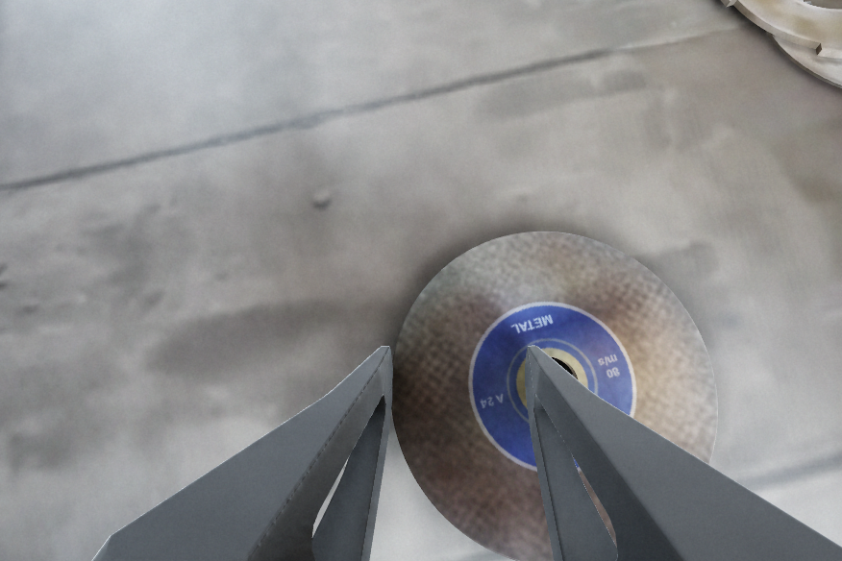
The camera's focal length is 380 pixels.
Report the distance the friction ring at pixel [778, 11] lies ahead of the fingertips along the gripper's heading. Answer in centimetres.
10.5 centimeters more.
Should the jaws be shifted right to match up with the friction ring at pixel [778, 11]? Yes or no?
Yes.
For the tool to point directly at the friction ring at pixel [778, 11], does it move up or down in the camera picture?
Should be up.
